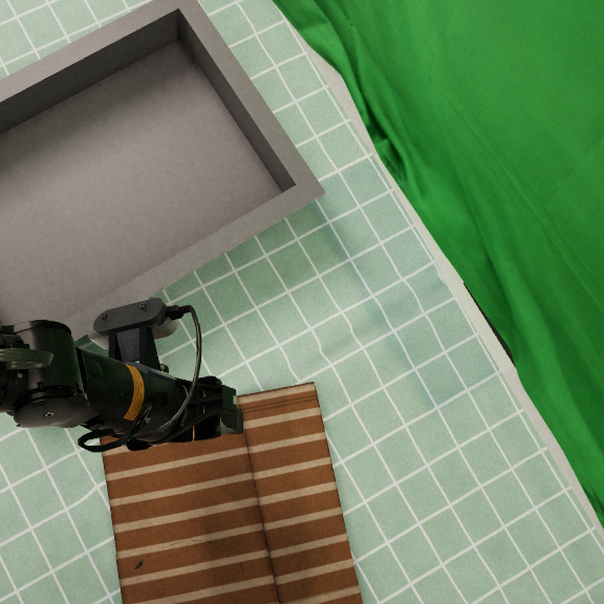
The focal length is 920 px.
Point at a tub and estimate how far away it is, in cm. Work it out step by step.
Position in the image: (84, 229)
Endpoints: (33, 61), (165, 288)
Span in the image = √((165 − 33)² + (288 − 61)²) = 263 px
Actual span ≈ 28.0 cm
Distance = focal length × actual span / span in the image = 920 × 28.0 / 263 = 97.9 cm
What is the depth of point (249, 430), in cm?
95.0
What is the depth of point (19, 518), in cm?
92.4
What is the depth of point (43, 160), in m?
1.007
